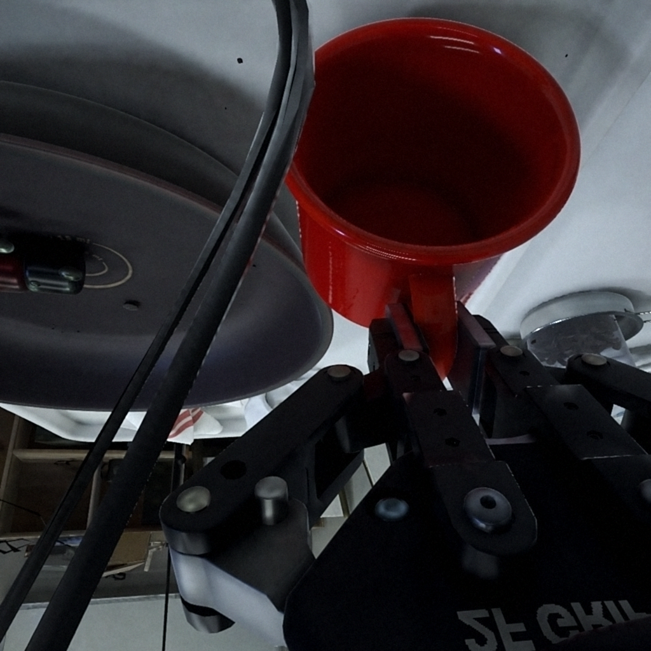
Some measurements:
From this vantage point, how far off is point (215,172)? roughly 21.3 centimeters
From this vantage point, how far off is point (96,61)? roughly 19.3 centimeters
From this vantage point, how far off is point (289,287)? roughly 33.0 centimeters
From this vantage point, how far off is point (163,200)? roughly 26.1 centimeters
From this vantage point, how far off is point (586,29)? roughly 18.7 centimeters
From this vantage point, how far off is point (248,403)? roughly 50.5 centimeters
